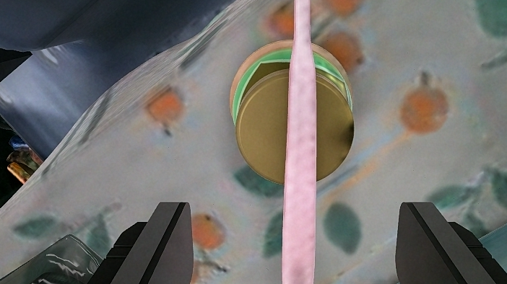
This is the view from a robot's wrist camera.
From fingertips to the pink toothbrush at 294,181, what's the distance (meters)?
0.059 m
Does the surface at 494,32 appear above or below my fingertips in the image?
Above
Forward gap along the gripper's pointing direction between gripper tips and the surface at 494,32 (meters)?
0.119 m
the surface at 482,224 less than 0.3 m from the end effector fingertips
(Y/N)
Y
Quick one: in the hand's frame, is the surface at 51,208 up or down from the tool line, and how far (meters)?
0.054 m down
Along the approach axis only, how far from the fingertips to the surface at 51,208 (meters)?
0.121 m
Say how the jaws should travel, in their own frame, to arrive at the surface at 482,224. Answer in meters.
0.111 m right; 0.064 m down; 0.121 m forward
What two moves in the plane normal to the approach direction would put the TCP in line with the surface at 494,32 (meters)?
0.102 m right; 0.043 m up
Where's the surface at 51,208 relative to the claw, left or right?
Left
